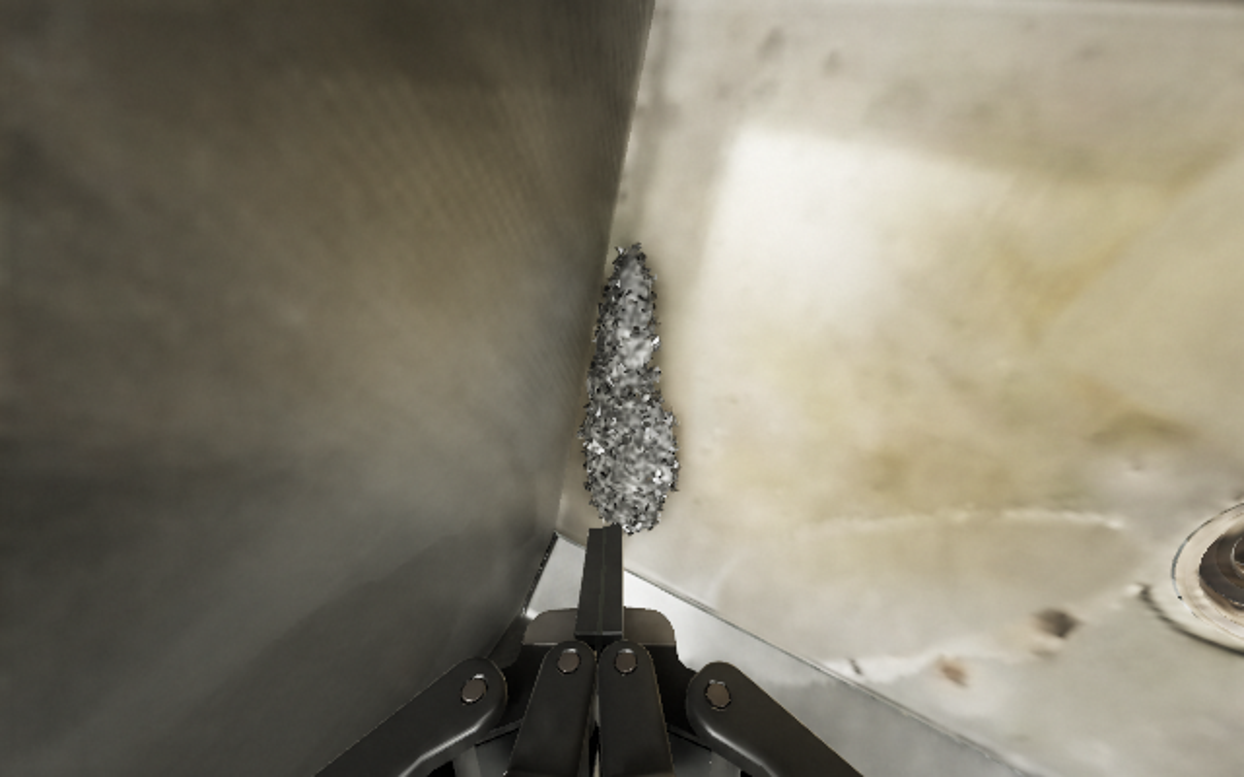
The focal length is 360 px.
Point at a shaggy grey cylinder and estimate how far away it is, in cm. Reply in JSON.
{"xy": [628, 453], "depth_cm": 19.4}
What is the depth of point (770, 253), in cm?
15.8
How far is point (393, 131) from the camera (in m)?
0.07
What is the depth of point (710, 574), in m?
0.22
